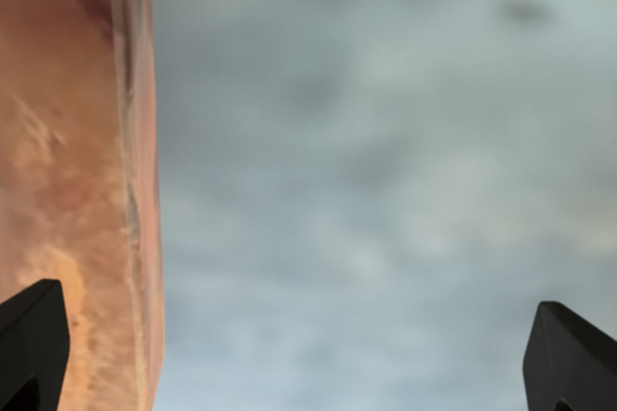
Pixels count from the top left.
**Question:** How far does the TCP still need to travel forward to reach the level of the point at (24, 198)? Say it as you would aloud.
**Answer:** sixty-two millimetres

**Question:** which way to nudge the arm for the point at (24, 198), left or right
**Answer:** left

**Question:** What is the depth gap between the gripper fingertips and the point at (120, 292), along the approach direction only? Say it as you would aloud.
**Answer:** sixty-five millimetres

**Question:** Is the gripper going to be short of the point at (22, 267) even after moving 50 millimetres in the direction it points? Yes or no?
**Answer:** yes

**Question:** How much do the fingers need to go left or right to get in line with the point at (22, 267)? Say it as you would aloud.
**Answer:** left seventy-one millimetres

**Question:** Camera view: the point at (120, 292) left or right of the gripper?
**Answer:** left

